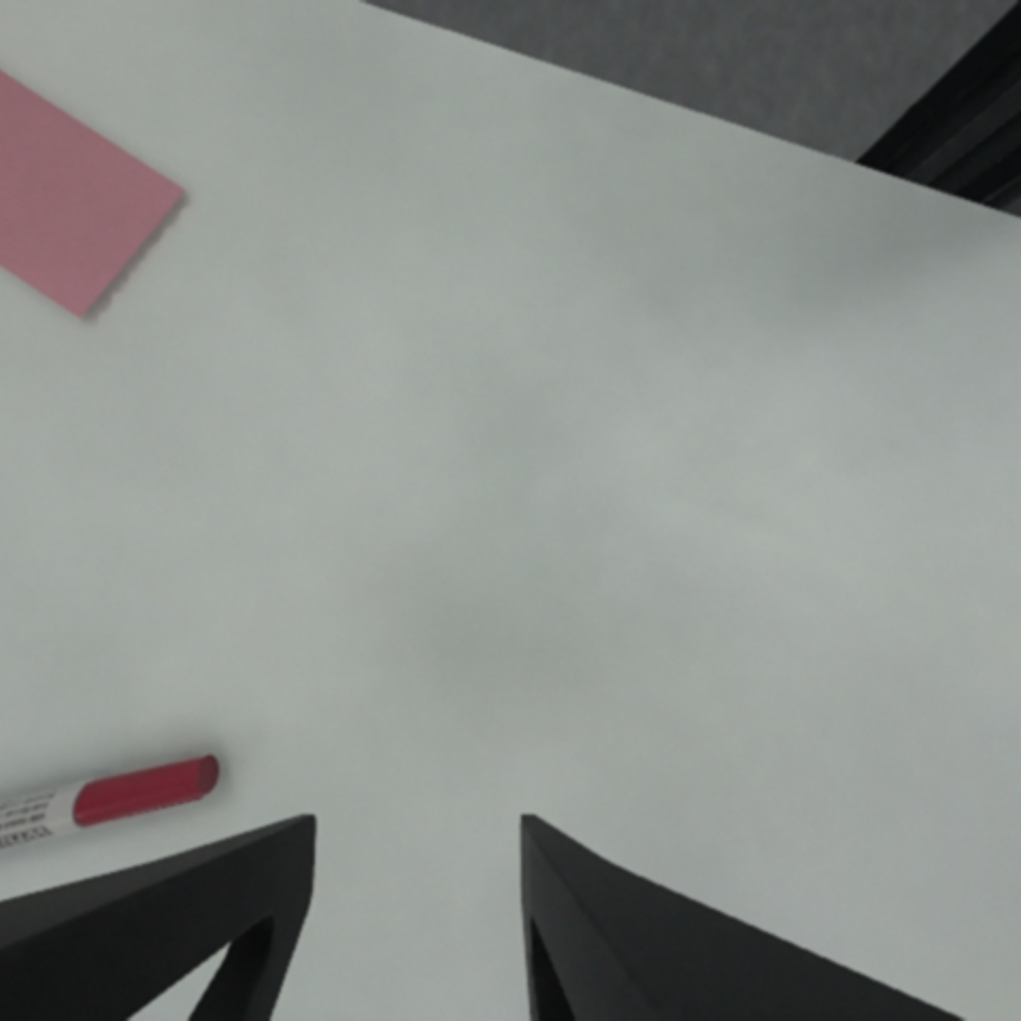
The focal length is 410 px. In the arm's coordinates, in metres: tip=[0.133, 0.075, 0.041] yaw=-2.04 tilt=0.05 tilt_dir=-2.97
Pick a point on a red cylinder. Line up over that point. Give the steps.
Red cylinder: pixel (101, 792)
Where the gripper would land: (447, 676)
Gap right in the image ≈ -0.129 m
Gap up in the image ≈ -0.037 m
Image right, in the arm's axes = (cos(yaw), sin(yaw)) = (cos(-2.04), sin(-2.04)) = (-0.452, -0.892)
Image up, in the arm's axes = (-sin(yaw), cos(yaw)) = (0.892, -0.452)
Move = gap right × image right + gap up × image up = -0.129 × (-0.452, -0.892) + (-0.037) × (0.892, -0.452) = (0.025, 0.132) m
New position = tip + move = (0.133, 0.075) + (0.025, 0.132) = (0.158, 0.207) m
Length of the move = √(0.025² + 0.132²) = 0.134 m
Lined up already (within 0.02 m)? 0.134 ≥ 0.02, so no
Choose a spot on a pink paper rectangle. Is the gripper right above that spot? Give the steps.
Pink paper rectangle: pixel (20, 145)
Where the gripper would land: (447, 676)
Gap right in the image ≈ -0.197 m
Gap up in the image ≈ 0.236 m
Image right, in the arm's axes = (cos(yaw), sin(yaw)) = (cos(-2.04), sin(-2.04)) = (-0.452, -0.892)
Image up, in the arm's axes = (-sin(yaw), cos(yaw)) = (0.892, -0.452)
Move = gap right × image right + gap up × image up = -0.197 × (-0.452, -0.892) + 0.236 × (0.892, -0.452) = (0.300, 0.069) m
New position = tip + move = (0.133, 0.075) + (0.300, 0.069) = (0.433, 0.144) m
Length of the move = √(0.300² + 0.069²) = 0.308 m
Lined up (within 0.02 m)? 0.308 ≥ 0.02, so no
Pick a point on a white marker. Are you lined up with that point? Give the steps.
White marker: pixel (1, 819)
Where the gripper would land: (447, 676)
Gap right in the image ≈ -0.163 m
Gap up in the image ≈ -0.046 m
Image right, in the arm's axes = (cos(yaw), sin(yaw)) = (cos(-2.04), sin(-2.04)) = (-0.452, -0.892)
Image up, in the arm's axes = (-sin(yaw), cos(yaw)) = (0.892, -0.452)
Move = gap right × image right + gap up × image up = -0.163 × (-0.452, -0.892) + (-0.046) × (0.892, -0.452) = (0.033, 0.166) m
New position = tip + move = (0.133, 0.075) + (0.033, 0.166) = (0.166, 0.241) m
Length of the move = √(0.033² + 0.166²) = 0.169 m
Lined up (within 0.02 m)? 0.169 ≥ 0.02, so no
